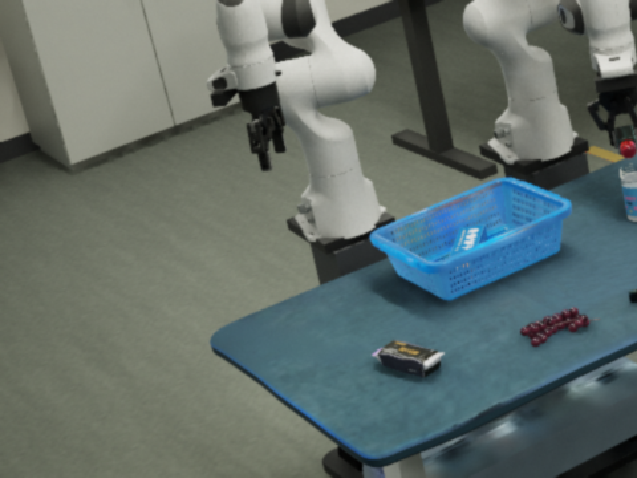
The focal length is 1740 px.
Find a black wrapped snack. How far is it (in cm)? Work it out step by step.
Position in the image: (425, 360)
Edges: (378, 349), (439, 367)
Span in pixels = sqrt((439 - 378)**2 + (367 - 349)**2) = 64 px
True span ~ 12.0 cm
Depth = focal length * true span / span in pixels = 1740 * 12.0 / 64 = 326.2 cm
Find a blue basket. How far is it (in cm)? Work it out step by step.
Position in the image: (510, 238)
Edges: (397, 272), (567, 199)
Span in pixels = sqrt((567 - 397)**2 + (272 - 199)**2) = 185 px
True span ~ 36.6 cm
Depth = focal length * true span / span in pixels = 1740 * 36.6 / 185 = 344.2 cm
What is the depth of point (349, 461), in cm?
417.9
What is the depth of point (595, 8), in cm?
334.9
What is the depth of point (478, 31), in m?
3.74
